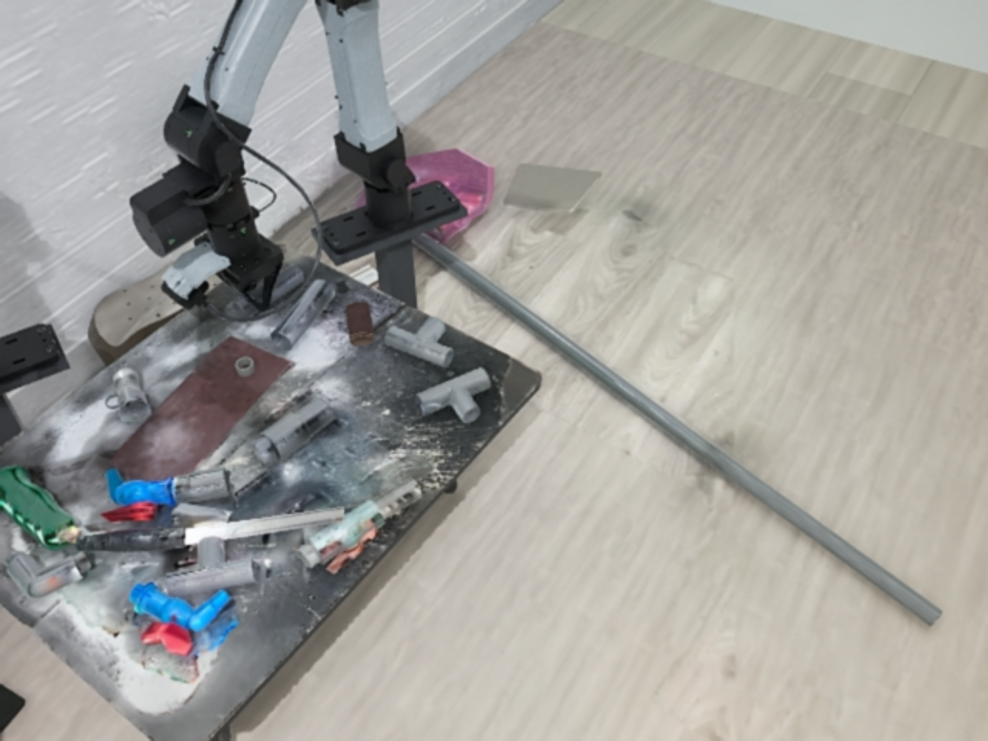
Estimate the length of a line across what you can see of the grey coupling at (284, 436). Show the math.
Physical size ~ 9.9 cm
Opposite edges: (256, 456), (329, 406)
Size in the image = sqrt((329 - 256)**2 + (456 - 406)**2) = 88 px
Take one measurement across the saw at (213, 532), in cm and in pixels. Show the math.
Physical size ~ 28.1 cm
Opposite edges: (75, 546), (343, 519)
Size in the image = sqrt((343 - 75)**2 + (546 - 519)**2) = 269 px
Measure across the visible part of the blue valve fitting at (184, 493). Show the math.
Physical size ~ 12.7 cm
Opposite edges: (109, 495), (229, 492)
Size in the image = sqrt((229 - 109)**2 + (495 - 492)**2) = 120 px
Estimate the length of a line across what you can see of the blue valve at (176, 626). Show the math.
Physical size ~ 5.2 cm
Opposite edges: (173, 654), (179, 599)
Size in the image = sqrt((179 - 173)**2 + (654 - 599)**2) = 55 px
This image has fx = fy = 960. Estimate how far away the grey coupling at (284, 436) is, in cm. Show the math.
Depth = focal length * physical size / size in the image = 960 * 9.9 / 88 = 108.0 cm
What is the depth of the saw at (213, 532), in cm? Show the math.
Depth = focal length * physical size / size in the image = 960 * 28.1 / 269 = 100.3 cm
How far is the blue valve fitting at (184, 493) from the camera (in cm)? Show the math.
Depth = focal length * physical size / size in the image = 960 * 12.7 / 120 = 101.6 cm
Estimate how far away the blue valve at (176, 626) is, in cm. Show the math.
Depth = focal length * physical size / size in the image = 960 * 5.2 / 55 = 90.8 cm
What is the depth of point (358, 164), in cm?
124.0
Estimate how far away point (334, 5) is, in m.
1.08
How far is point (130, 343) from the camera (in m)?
1.39
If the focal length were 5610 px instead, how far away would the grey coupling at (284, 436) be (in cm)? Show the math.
Depth = focal length * physical size / size in the image = 5610 * 9.9 / 88 = 631.1 cm
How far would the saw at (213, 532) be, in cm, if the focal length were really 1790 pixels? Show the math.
Depth = focal length * physical size / size in the image = 1790 * 28.1 / 269 = 187.0 cm
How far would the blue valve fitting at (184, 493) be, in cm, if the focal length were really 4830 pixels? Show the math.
Depth = focal length * physical size / size in the image = 4830 * 12.7 / 120 = 511.2 cm
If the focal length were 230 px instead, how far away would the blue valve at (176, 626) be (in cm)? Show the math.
Depth = focal length * physical size / size in the image = 230 * 5.2 / 55 = 21.7 cm
